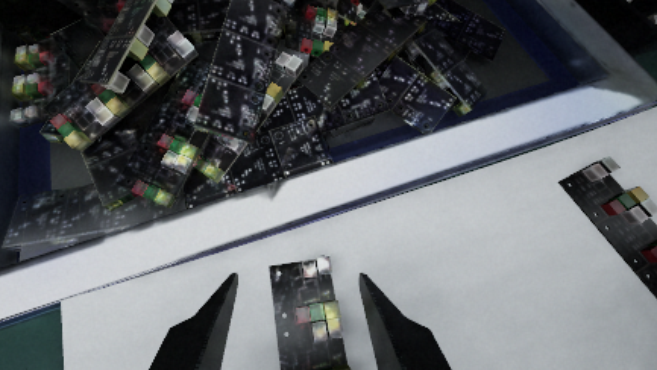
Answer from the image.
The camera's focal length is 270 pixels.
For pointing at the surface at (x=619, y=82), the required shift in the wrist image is up.
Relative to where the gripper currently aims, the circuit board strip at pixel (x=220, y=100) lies 5.1 cm left and 6.5 cm up.
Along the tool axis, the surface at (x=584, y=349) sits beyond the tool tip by 1.9 cm.
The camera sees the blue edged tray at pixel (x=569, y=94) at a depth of 20.7 cm.
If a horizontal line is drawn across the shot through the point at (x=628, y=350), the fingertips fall above it.
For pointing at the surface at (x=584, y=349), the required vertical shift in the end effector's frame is down.
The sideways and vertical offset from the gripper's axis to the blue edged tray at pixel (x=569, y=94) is 21.0 cm right and 6.7 cm up.
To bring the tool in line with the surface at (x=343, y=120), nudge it right.
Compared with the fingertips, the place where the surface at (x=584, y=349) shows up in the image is lower.
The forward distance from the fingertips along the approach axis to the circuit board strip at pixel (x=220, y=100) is 9.4 cm.
